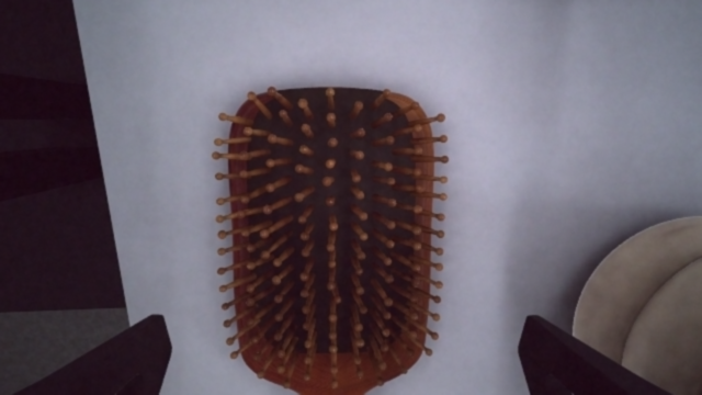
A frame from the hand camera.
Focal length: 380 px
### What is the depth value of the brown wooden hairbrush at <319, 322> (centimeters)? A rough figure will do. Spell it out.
Sixteen centimetres.

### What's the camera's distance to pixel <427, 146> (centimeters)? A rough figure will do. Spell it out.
Fifteen centimetres.

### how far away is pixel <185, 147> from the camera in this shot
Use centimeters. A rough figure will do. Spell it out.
Seventeen centimetres.

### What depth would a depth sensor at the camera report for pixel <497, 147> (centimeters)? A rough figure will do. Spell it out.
Seventeen centimetres.

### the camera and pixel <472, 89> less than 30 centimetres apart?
Yes.

